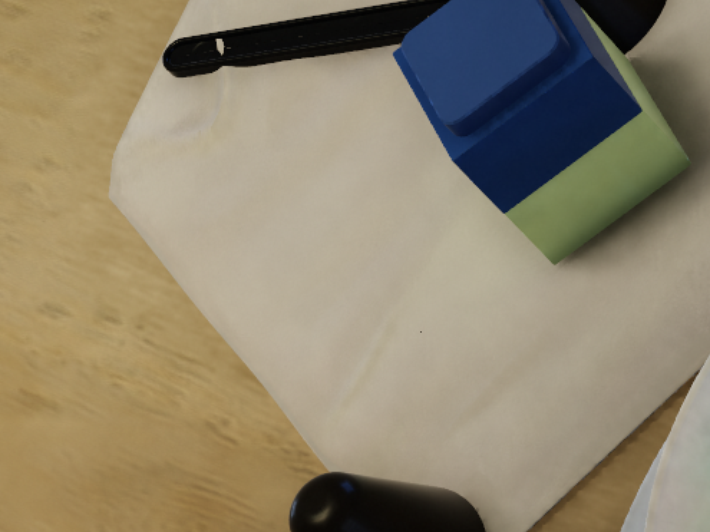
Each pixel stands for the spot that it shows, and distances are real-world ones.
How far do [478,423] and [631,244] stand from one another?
43 millimetres

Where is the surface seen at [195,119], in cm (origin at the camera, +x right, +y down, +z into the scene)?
(-3.1, -2.9, 117.5)

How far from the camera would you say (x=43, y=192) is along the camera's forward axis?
46.84 inches

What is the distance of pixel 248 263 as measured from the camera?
45.15 inches

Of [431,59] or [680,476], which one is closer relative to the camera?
[680,476]

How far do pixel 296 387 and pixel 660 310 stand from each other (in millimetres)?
78

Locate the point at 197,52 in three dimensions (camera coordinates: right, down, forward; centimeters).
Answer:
(-3.1, -4.2, 118.1)

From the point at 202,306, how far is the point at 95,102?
6.5cm

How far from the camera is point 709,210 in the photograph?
1092mm

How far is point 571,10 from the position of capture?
109.1cm

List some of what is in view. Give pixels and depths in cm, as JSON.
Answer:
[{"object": "blue toy block", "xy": [544, 92], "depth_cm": 107.5}]

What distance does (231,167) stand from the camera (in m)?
1.163

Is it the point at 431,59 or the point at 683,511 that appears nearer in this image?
the point at 683,511

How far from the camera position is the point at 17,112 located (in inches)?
47.46

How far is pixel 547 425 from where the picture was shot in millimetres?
1087

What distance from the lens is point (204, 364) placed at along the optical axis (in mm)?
1143

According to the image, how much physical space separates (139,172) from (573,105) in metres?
0.127
